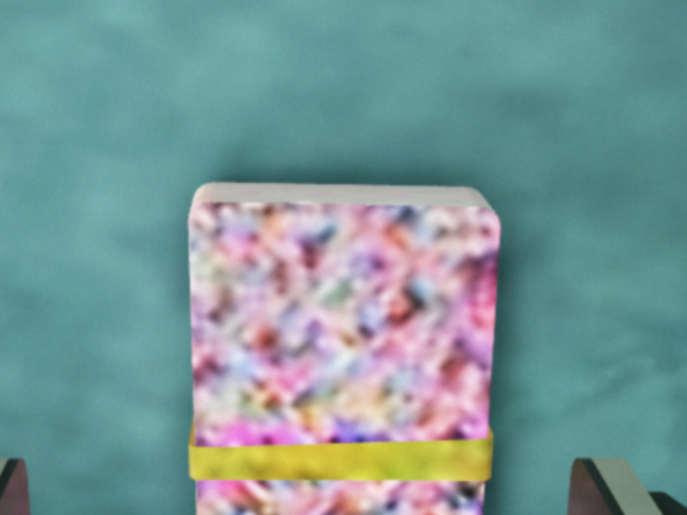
### What's the distance from my viewpoint to the spot at column 672, row 42? Answer in centimetres. Digits only.
20.8

### From this vantage point, how far off is the pink patterned card pack seen at column 370, row 390? Answer in centimetres. Digits only.
20.8

### I'm wondering how far the pink patterned card pack seen at column 370, row 390 is from the spot at column 644, row 248. Answer in centimetres. Digits only.
6.1

### If I drew a straight line from the spot at column 496, row 131 to the spot at column 203, row 210, how long would it be? Answer in centimetres. Digits only.
5.8

### how far away is the spot at column 496, row 131 from the camera in this shot
Answer in centimetres. Digits only.
21.0

